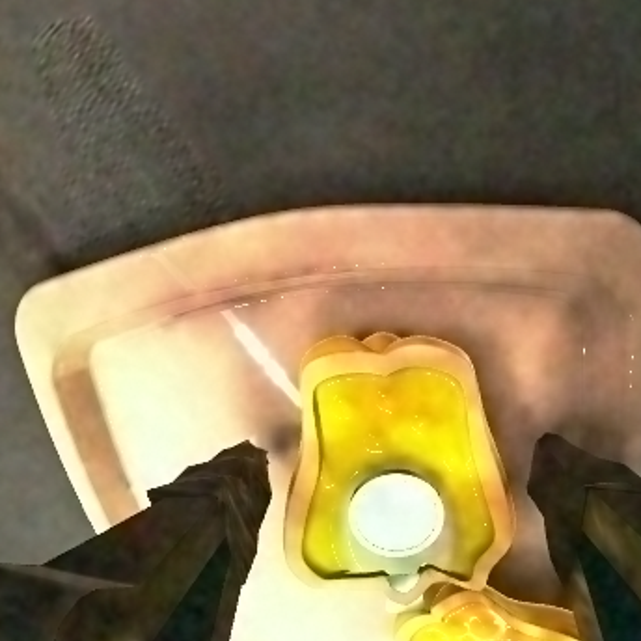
### What distance is the yellow vegetable near x=390, y=464 from the camera at? Measure in inches. Just the number.
3.8

### Along the viewing direction, how far away is pixel x=513, y=353? Measure in inches. Just the number.
4.2

### Estimate depth: pixel x=77, y=109. Measure in inches. Just the number.
4.0

### What depth does the camera see pixel x=464, y=457 at? Measure in inches. Just the number.
3.8

### In this image, which is closer: pixel x=500, y=610 or pixel x=161, y=515?
pixel x=161, y=515

### In three-dimensional space, how far apart are pixel x=77, y=109 and the yellow vegetable near x=390, y=464? Measure in inches. Just the number.
3.9

### What is the depth value of pixel x=558, y=496? Measure in inches. Just the number.
3.6

### Could you tell me how far apart pixel x=161, y=515 and pixel x=464, y=457 really are? Measure in inches. Just the number.
2.2

